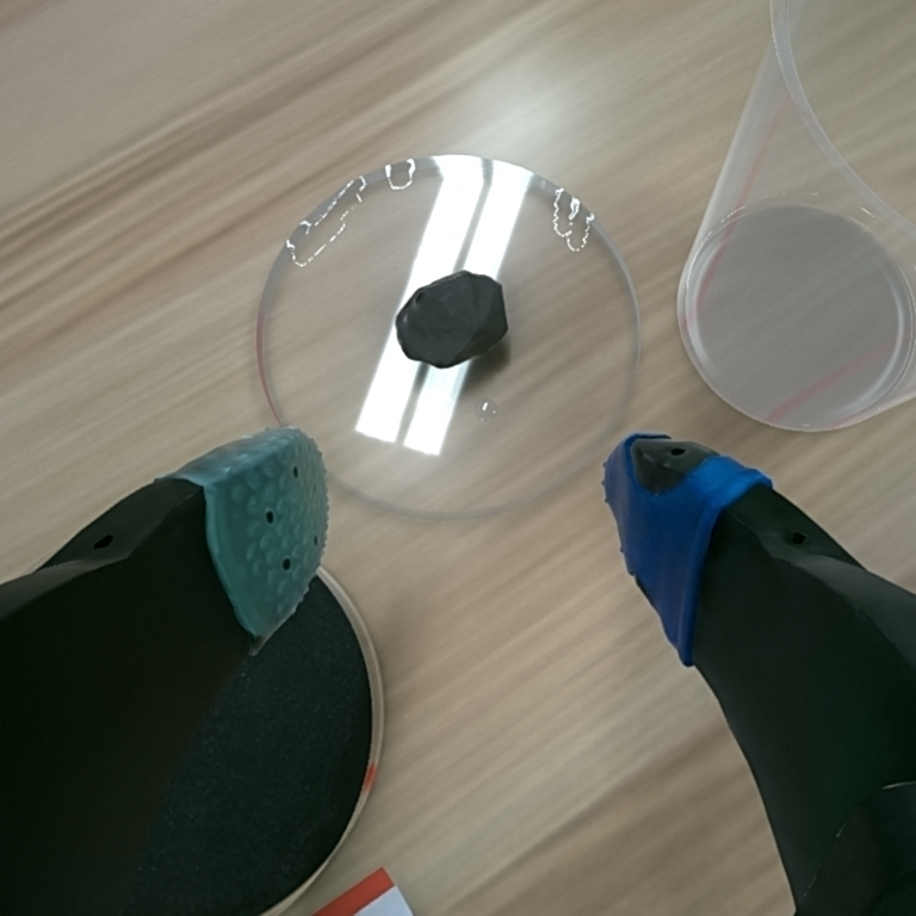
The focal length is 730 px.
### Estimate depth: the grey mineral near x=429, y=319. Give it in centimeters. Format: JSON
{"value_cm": 16.5}

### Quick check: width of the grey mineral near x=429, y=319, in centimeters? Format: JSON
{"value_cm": 2.7}

